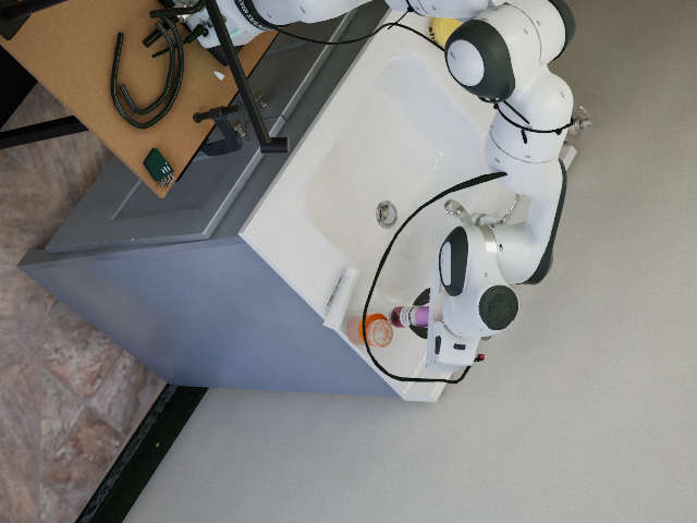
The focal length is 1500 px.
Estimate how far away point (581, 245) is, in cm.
278.1
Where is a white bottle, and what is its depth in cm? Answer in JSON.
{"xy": [405, 313], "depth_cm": 266.2}
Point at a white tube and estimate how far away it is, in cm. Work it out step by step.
Position in the image: (334, 313)
Edges: (329, 327), (347, 276)
Span in the image = √((347 − 329)² + (327 − 276)²) = 54 px
Actual span ≈ 9.6 cm
Depth = focal length × actual span / span in the image = 1500 × 9.6 / 54 = 266.7 cm
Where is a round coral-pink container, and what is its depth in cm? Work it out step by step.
Position in the image: (375, 331)
Edges: (379, 319), (379, 347)
Span in the image = 347 − 319 = 28 px
Actual span ≈ 4.9 cm
Depth = focal length × actual span / span in the image = 1500 × 4.9 / 28 = 262.5 cm
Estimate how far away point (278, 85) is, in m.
2.915
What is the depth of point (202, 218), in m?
2.710
